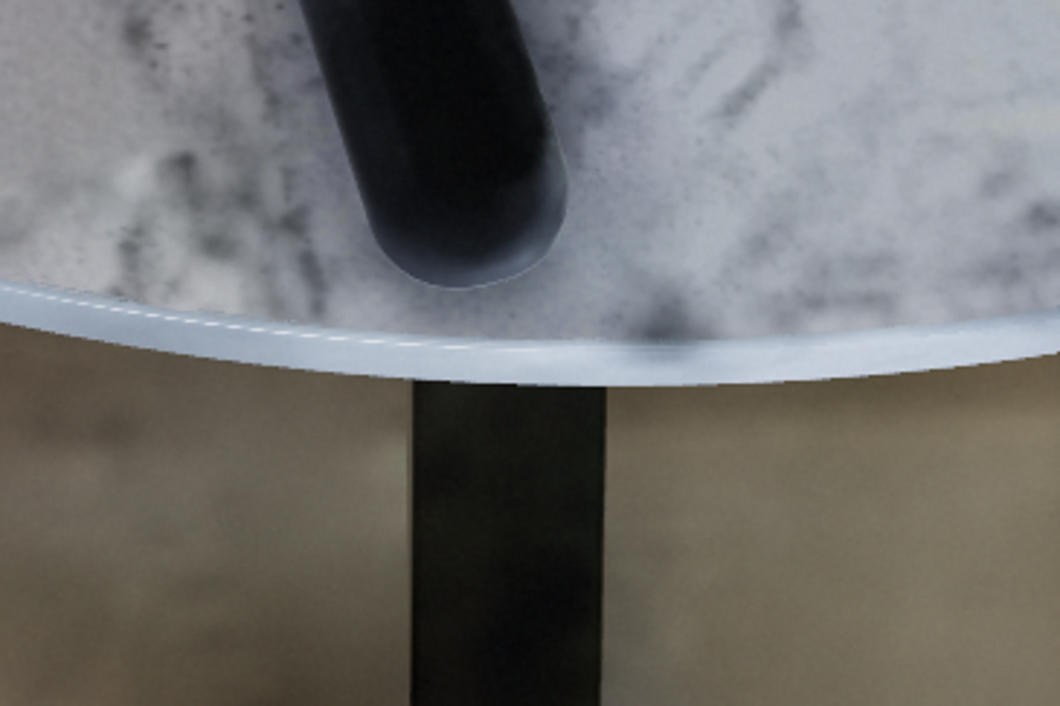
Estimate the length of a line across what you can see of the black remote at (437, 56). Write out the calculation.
True size ≈ 3.9 cm
Endpoints: (326, 92), (522, 30)
Size in the image = √((522 - 326)² + (92 - 30)²) = 206 px
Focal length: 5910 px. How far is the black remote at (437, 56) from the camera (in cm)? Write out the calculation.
Depth = focal length × true size / size in the image = 5910 × 3.9 / 206 = 111.9 cm
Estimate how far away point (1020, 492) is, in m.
1.874
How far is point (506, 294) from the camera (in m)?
1.109
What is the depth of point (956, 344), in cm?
111.0
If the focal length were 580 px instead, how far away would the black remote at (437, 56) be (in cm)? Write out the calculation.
Depth = focal length × true size / size in the image = 580 × 3.9 / 206 = 11.0 cm
